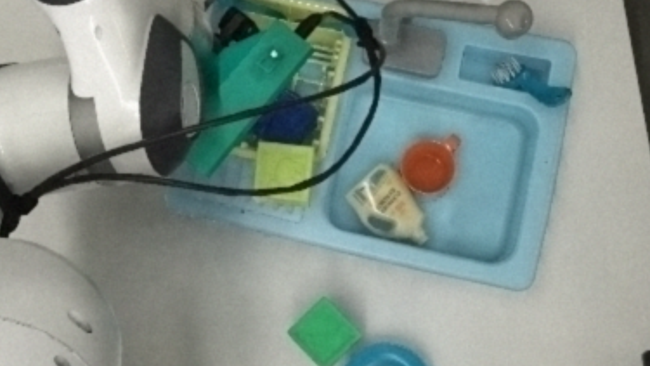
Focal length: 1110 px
the orange container at (x=423, y=172) grip opening: 6 cm
width across the green block at (x=326, y=332): 6 cm
the orange container at (x=423, y=172) depth value: 120 cm
